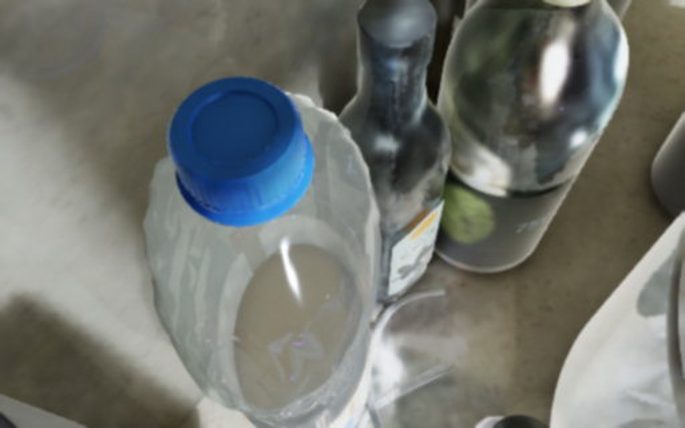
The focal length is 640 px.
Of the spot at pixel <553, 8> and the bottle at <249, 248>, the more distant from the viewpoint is the spot at pixel <553, 8>.
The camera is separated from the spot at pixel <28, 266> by twenty-one centimetres.
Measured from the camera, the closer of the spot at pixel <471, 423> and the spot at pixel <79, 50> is the spot at pixel <79, 50>.
